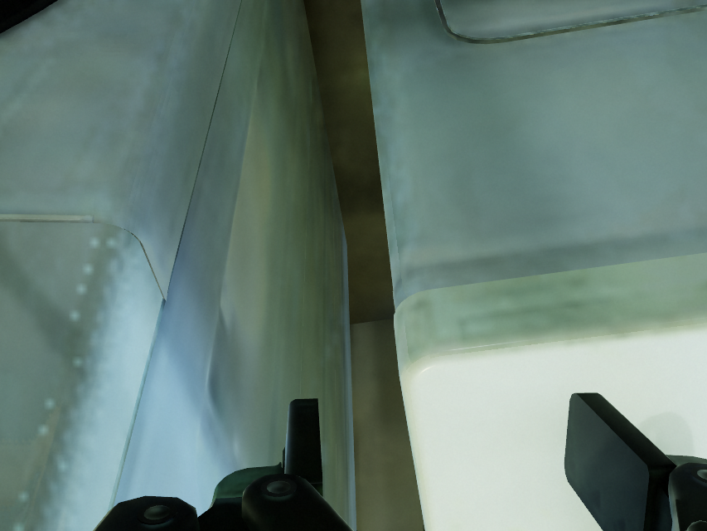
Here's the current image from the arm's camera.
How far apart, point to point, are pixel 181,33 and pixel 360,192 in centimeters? The distance from pixel 181,33 to pixel 360,192 is 91.5 centimetres.
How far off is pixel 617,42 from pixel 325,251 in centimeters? Measured point to point, pixel 325,251 and pixel 617,42 are 60.4 centimetres apart.
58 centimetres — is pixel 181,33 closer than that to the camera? Yes
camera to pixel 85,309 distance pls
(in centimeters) In this image, the depth of pixel 85,309 is roughly 22.0 centimetres.
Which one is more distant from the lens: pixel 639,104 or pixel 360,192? Out of pixel 639,104 and pixel 360,192, the one further from the camera is pixel 360,192.
